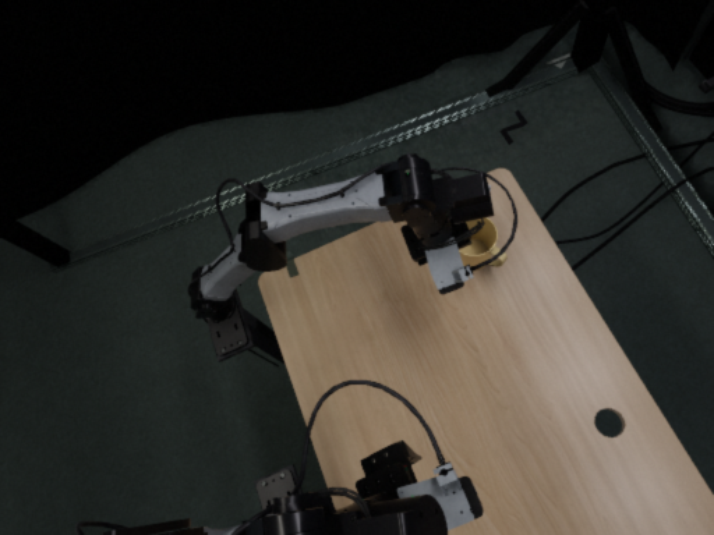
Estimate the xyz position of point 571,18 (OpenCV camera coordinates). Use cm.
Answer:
(66.3, -77.1, 166.3)

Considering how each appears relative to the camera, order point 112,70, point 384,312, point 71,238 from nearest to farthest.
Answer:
1. point 384,312
2. point 112,70
3. point 71,238

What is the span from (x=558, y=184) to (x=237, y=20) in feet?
3.768

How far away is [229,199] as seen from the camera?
6.367 ft

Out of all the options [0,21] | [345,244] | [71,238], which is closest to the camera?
[345,244]

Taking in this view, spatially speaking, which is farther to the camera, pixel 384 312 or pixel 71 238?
pixel 71 238

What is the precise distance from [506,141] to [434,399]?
1.158 metres

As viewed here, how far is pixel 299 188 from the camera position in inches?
76.77

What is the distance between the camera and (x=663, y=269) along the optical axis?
163.5cm

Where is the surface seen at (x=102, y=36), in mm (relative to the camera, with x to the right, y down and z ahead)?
(-794, -720, 1674)

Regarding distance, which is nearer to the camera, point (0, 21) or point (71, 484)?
point (0, 21)

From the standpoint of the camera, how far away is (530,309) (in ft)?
3.421

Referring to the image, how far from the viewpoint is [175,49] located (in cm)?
175.5

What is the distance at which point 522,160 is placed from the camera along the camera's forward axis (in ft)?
6.021

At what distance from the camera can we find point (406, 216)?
0.730 metres

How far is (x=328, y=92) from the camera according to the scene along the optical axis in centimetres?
194.7

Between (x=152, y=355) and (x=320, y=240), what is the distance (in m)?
0.693

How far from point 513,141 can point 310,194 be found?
1316mm

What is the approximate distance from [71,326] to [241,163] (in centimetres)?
84.8

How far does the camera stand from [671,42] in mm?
1791

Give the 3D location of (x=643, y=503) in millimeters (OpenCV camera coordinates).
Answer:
(477, 393, 894)

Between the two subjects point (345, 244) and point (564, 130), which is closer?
point (345, 244)

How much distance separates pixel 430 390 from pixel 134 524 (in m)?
1.176
